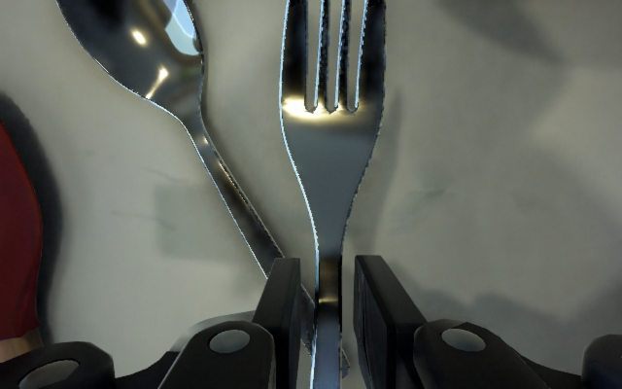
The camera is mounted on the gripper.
Between the silver spoon @ (135, 40) and the silver fork @ (328, 189), how far is it?
A: 15.8 cm B: 26.6 cm C: 9.4 cm D: 5.6 cm
C
What's the depth to the silver fork @ (328, 189)?
A: 17.4 cm B: 8.4 cm
B
distance camera the silver spoon @ (135, 40)
A: 11.5 cm B: 8.2 cm C: 16.3 cm
A
In the actual world, the spot at (405, 272) is how far from the spot at (116, 170)?
A: 37.6 cm B: 12.5 cm C: 21.7 cm D: 7.2 cm
B
How far is the spot at (61, 171) from me, looking through this camera?
A: 7.6 cm B: 4.6 cm C: 2.8 cm D: 12.5 cm
D
